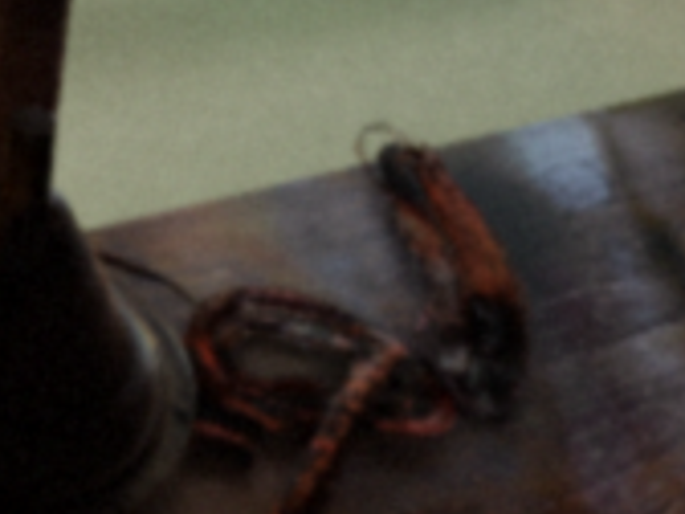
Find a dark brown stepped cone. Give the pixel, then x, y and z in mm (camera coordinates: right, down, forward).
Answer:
(14, 430), at (-158, 84, 696)

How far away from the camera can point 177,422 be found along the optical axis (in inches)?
30.22

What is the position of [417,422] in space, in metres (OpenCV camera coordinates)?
(0.041, 0.092, 0.831)

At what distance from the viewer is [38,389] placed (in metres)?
0.689

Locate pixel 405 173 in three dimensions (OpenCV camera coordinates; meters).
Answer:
(0.037, -0.051, 0.940)

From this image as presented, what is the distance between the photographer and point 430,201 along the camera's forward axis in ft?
3.036

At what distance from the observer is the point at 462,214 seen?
940mm

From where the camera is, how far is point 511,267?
92.0 cm

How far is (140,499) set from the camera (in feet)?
2.394

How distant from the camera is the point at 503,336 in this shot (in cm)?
86.8

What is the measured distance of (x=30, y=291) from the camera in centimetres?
66.6
